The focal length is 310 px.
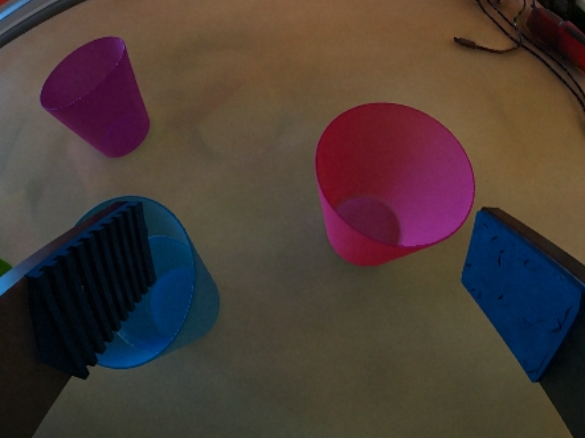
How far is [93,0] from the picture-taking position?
0.377m

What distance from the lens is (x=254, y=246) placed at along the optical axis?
204 millimetres

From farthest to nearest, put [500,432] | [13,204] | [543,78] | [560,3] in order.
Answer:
[560,3]
[543,78]
[13,204]
[500,432]

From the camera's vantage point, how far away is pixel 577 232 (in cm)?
19.9

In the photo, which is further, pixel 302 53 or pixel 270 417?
pixel 302 53

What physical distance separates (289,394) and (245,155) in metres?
0.171

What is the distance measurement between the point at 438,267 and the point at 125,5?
0.533m

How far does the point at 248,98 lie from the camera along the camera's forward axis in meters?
0.254

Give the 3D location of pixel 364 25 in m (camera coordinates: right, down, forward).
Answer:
(0.079, -0.219, 0.296)

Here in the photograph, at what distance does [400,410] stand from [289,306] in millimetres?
100

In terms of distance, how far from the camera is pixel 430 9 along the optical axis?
12.50 inches

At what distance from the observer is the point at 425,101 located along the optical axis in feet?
0.823

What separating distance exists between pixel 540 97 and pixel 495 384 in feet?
1.036

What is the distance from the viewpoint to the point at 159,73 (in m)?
0.274

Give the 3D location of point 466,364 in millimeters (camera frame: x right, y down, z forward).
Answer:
(116, 98, 169)

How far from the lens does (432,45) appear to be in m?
0.284

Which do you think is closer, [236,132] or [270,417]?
[270,417]
